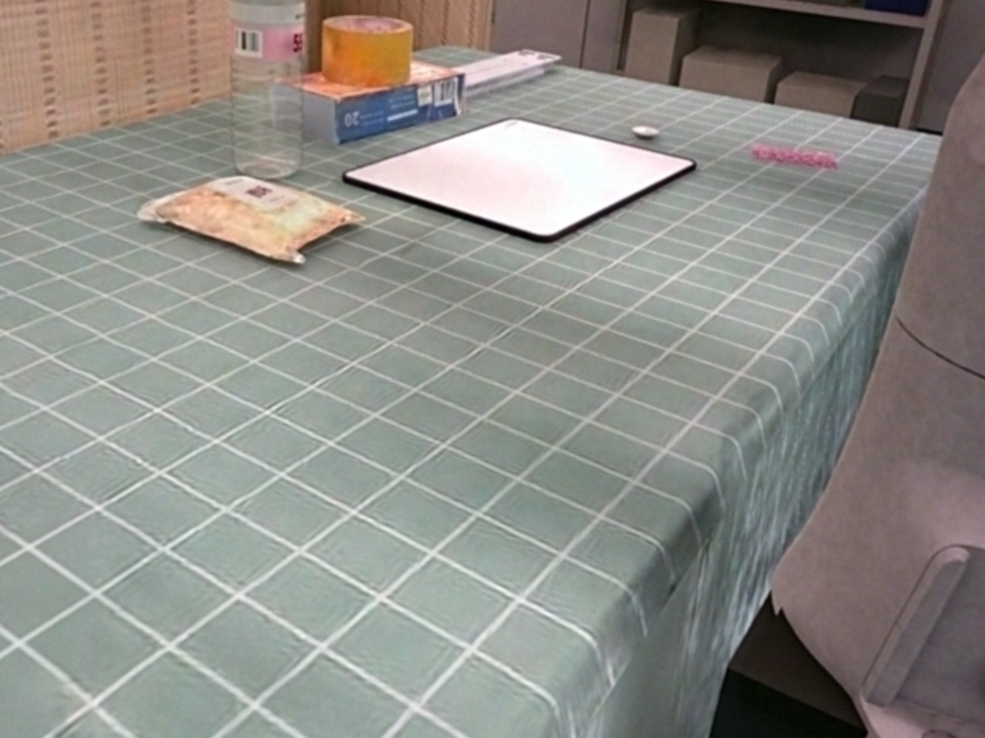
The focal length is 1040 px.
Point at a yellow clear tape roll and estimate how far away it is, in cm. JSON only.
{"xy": [349, 47], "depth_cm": 106.3}
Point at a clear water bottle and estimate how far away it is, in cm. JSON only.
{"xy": [275, 16], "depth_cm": 87.5}
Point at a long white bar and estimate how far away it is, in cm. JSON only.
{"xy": [511, 74], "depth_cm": 132.3}
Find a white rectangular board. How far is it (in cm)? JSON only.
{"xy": [548, 165], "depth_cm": 101.0}
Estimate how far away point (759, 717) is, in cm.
42.8
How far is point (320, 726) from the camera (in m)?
0.386
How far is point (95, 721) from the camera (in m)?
0.382
